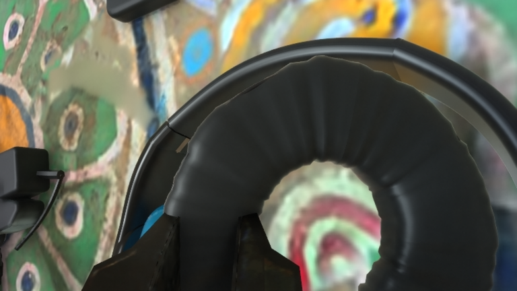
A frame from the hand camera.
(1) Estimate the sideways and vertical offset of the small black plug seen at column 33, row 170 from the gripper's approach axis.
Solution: Left by 0.147m, then down by 0.079m.
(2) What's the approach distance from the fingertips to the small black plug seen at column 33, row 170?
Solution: About 0.140m.
